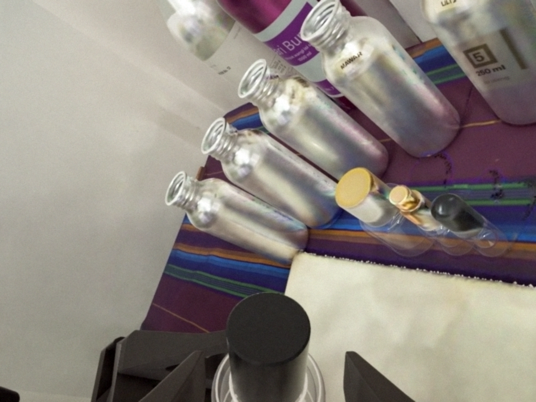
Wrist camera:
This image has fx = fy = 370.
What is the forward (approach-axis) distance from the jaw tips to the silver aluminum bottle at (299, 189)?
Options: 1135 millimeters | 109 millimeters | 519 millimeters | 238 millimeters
238 millimeters
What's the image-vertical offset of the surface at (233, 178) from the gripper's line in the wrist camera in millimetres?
up 7 millimeters
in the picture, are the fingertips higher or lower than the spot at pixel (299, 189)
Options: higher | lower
lower
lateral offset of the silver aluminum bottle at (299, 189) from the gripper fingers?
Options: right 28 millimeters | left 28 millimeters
right 28 millimeters
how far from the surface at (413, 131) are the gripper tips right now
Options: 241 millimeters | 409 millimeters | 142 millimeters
241 millimeters
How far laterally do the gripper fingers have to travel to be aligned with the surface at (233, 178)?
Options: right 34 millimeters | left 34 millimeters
left 34 millimeters
